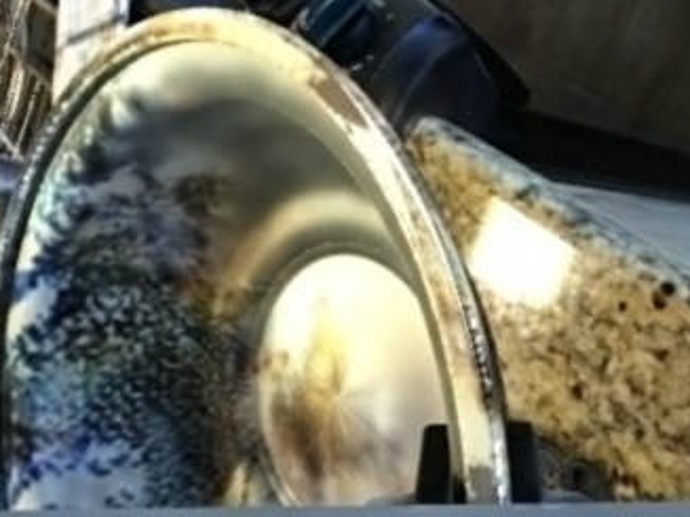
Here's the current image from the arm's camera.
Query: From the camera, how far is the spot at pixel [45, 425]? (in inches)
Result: The camera is 13.0 in from the spot at pixel [45, 425].
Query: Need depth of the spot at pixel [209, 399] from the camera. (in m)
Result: Around 0.343 m.
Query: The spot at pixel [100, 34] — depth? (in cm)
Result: The camera is 70.3 cm from the spot at pixel [100, 34].
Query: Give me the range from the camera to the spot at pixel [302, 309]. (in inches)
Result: The spot at pixel [302, 309] sits about 12.3 in away.
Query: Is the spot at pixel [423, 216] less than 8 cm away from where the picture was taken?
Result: nope
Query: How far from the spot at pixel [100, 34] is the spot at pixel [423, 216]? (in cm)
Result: About 59.9 cm, straight-line.
